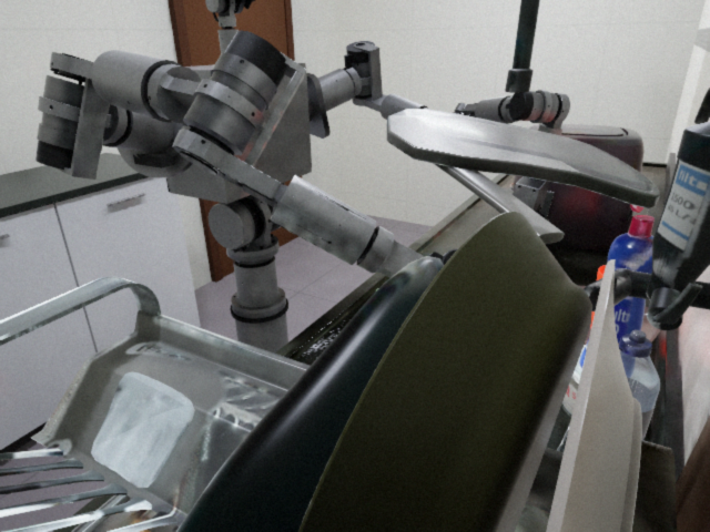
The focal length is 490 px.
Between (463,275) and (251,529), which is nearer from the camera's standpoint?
(463,275)

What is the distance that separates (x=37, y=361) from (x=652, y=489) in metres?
1.905

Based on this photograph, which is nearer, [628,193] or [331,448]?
[331,448]

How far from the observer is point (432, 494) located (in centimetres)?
13.1

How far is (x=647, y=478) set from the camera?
0.842ft

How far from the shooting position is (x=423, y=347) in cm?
13.8

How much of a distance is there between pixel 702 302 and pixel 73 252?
1810 mm

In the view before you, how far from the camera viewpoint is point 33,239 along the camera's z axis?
158.7cm

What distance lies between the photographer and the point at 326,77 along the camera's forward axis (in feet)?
3.982

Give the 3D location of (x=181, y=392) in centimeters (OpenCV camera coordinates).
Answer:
(-15.2, 11.1, 42.8)

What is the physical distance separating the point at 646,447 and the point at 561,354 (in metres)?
0.176

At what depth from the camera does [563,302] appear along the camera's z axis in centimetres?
17.2

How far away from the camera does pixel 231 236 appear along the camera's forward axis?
1.085m

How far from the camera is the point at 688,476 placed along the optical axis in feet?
1.264

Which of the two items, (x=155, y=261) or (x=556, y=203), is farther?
(x=155, y=261)

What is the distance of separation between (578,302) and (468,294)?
54 millimetres

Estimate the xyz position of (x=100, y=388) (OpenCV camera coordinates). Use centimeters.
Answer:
(-23.5, 11.3, 45.1)
